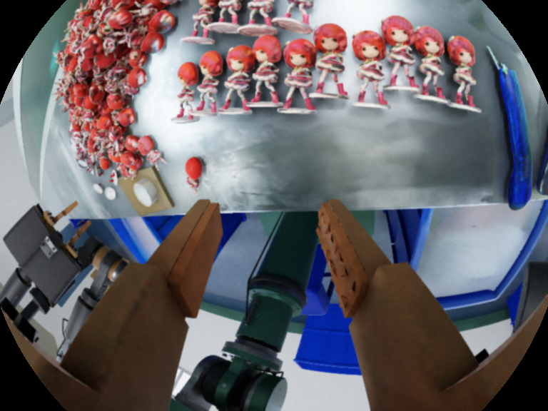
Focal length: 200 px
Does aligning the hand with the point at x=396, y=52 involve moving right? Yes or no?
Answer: yes
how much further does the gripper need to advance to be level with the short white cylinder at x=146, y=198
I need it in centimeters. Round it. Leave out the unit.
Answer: 15
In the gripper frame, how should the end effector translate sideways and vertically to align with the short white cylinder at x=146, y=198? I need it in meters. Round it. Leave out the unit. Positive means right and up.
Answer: -0.16, -0.06
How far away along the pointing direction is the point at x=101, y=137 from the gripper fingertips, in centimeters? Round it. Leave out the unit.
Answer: 12
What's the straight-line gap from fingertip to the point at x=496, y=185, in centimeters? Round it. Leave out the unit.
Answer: 20
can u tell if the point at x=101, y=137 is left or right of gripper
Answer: left
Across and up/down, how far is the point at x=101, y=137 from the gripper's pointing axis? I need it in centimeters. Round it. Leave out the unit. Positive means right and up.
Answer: -19, 3
